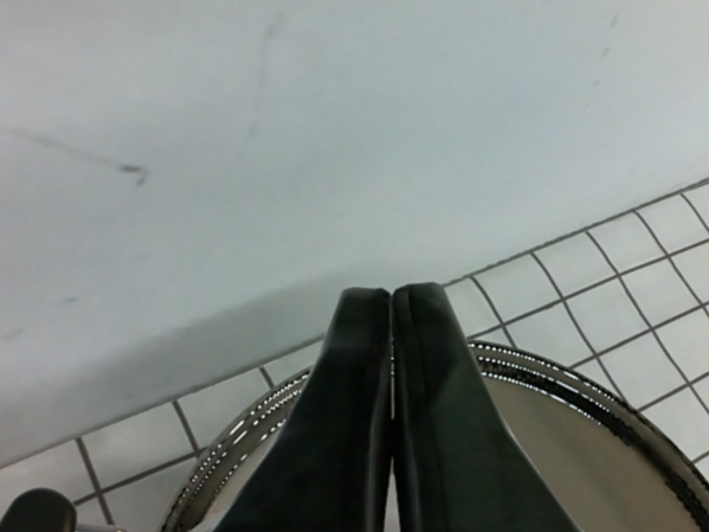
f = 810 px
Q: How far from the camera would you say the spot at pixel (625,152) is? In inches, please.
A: It's roughly 17.9 in from the lens.
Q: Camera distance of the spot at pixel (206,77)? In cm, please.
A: Estimated at 23.0 cm.
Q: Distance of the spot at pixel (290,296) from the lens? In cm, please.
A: Estimated at 38.7 cm.
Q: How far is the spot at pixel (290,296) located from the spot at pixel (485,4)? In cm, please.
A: approx 17.4 cm
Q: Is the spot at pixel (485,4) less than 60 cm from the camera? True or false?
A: true
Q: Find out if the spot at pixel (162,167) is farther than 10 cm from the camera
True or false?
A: true
